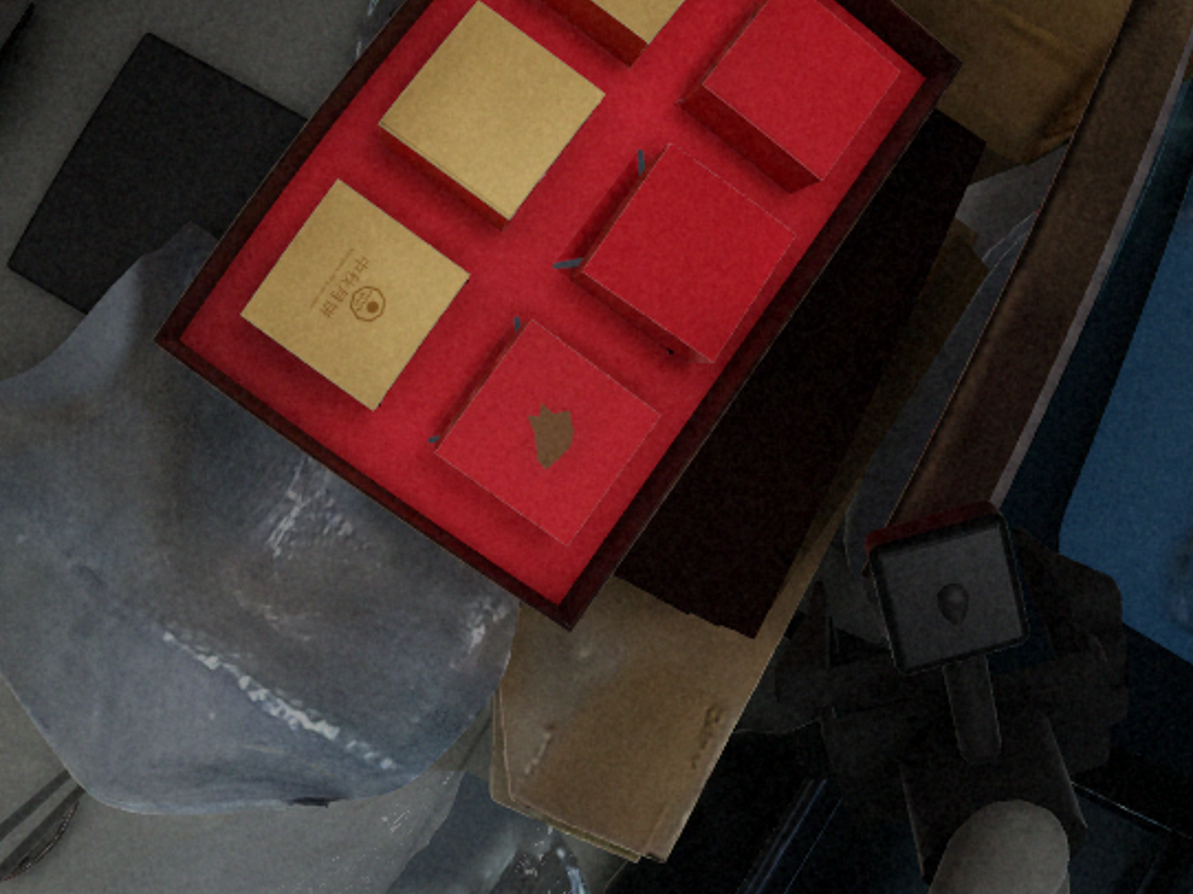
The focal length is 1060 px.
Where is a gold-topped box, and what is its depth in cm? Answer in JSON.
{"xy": [370, 300], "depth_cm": 48.8}
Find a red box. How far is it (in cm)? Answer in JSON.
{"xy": [542, 419], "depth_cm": 51.1}
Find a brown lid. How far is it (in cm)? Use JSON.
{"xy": [1059, 300], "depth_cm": 38.3}
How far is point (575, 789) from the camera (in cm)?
70.7
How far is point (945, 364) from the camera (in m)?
0.936
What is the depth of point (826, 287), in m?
0.618
